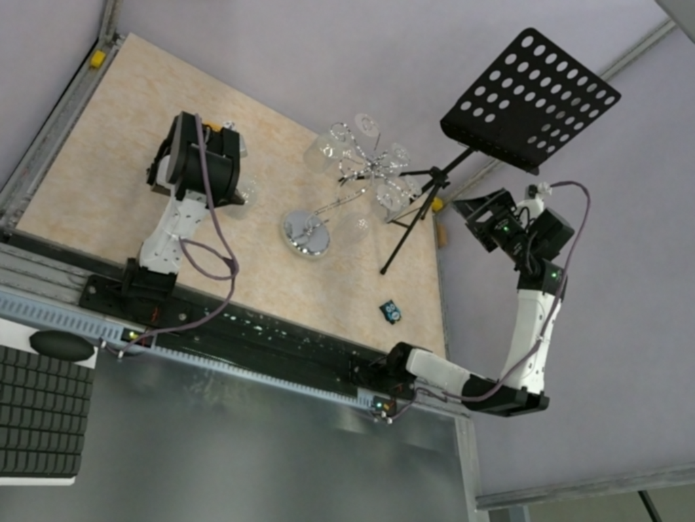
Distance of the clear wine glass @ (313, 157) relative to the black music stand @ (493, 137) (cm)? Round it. around 46 centimeters
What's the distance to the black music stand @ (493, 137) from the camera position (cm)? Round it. around 116 centimeters
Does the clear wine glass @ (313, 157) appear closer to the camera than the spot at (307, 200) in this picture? yes
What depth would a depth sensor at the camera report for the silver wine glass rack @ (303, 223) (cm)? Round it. around 127 centimeters
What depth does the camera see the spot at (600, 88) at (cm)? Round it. around 110 centimeters
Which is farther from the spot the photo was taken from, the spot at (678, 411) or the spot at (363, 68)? the spot at (363, 68)
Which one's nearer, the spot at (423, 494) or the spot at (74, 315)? the spot at (74, 315)
